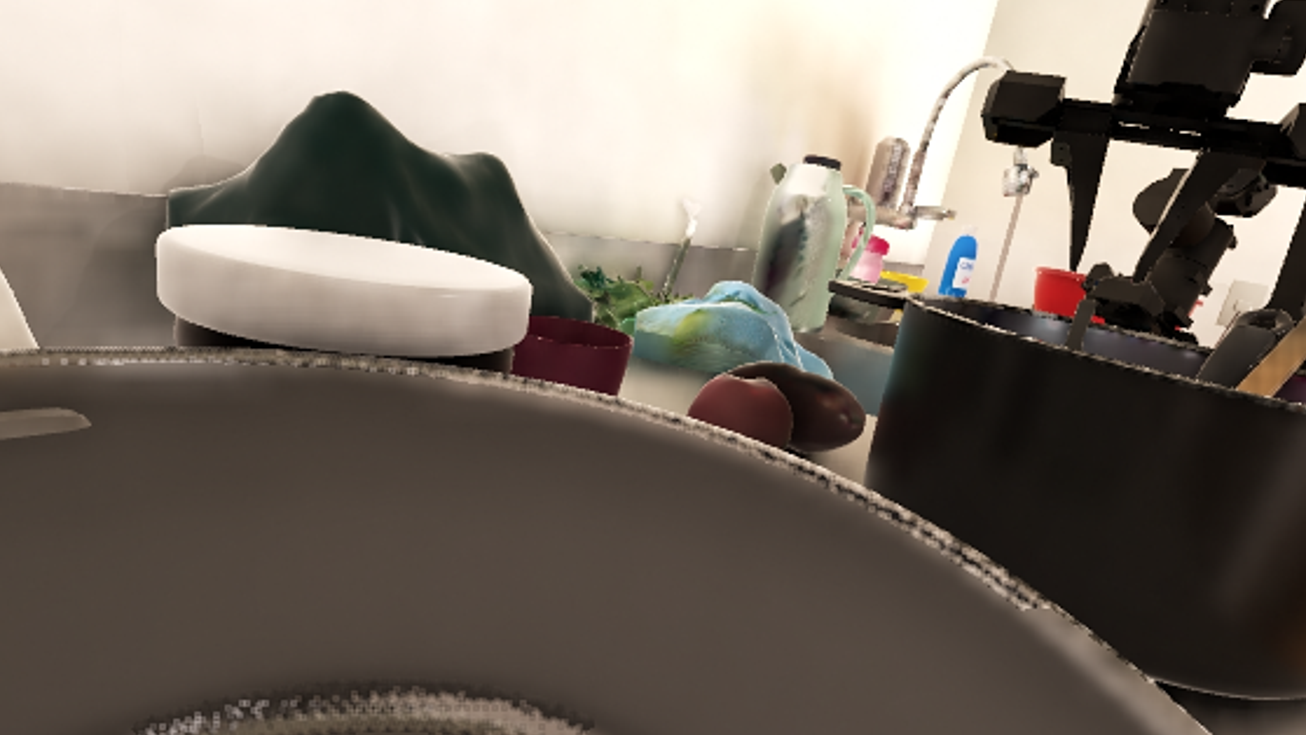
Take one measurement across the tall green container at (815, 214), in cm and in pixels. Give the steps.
Actual span ~ 21.5 cm
Edges: (799, 331), (827, 168)
Span in pixels = sqrt((827 - 799)**2 + (331 - 168)**2) = 165 px
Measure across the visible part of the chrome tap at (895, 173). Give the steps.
Actual span ~ 17.7 cm
Edges: (883, 138), (915, 227)
Span in pixels = sqrt((915 - 883)**2 + (227 - 138)**2) = 95 px
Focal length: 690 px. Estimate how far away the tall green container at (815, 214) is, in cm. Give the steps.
Distance from the camera = focal length * actual span / span in pixels = 690 * 21.5 / 165 = 89.9 cm
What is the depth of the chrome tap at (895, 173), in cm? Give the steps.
Distance from the camera = focal length * actual span / span in pixels = 690 * 17.7 / 95 = 128.6 cm
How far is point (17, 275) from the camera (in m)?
0.316
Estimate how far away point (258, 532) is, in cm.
15.6
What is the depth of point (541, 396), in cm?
16.3
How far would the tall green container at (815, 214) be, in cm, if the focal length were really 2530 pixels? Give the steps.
Distance from the camera = focal length * actual span / span in pixels = 2530 * 21.5 / 165 = 329.7 cm
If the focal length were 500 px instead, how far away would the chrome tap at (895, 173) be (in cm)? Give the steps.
Distance from the camera = focal length * actual span / span in pixels = 500 * 17.7 / 95 = 93.2 cm
